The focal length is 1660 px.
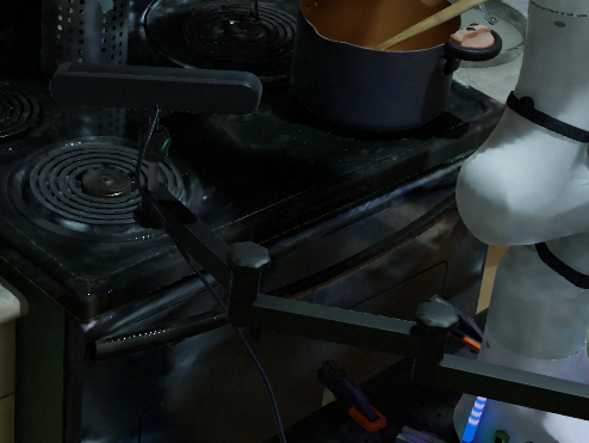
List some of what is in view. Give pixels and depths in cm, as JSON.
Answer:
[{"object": "dark pot", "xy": [345, 32], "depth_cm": 238.4}, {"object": "wooden spoon", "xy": [459, 10], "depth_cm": 226.4}]

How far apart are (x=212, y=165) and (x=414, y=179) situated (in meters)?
0.28

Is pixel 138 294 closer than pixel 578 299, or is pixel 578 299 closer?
pixel 578 299

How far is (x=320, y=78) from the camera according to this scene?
2.21m

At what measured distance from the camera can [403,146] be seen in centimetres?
223.6

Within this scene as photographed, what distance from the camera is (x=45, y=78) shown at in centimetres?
230.1

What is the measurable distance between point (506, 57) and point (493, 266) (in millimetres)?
370

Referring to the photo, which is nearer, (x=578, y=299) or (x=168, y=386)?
(x=578, y=299)

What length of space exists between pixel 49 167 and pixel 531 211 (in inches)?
27.48

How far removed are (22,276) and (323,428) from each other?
1.304 feet

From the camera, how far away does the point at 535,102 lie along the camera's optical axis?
5.420 ft

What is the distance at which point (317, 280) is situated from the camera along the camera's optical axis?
206.7 cm

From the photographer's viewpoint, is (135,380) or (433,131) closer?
(135,380)

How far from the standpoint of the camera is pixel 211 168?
2143 mm

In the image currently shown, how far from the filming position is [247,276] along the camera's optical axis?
1.32m

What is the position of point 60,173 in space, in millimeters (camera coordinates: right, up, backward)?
(-303, 62, -2141)

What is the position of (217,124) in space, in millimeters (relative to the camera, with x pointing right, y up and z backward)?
(-104, 130, -2238)

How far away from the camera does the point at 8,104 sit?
221.1 cm
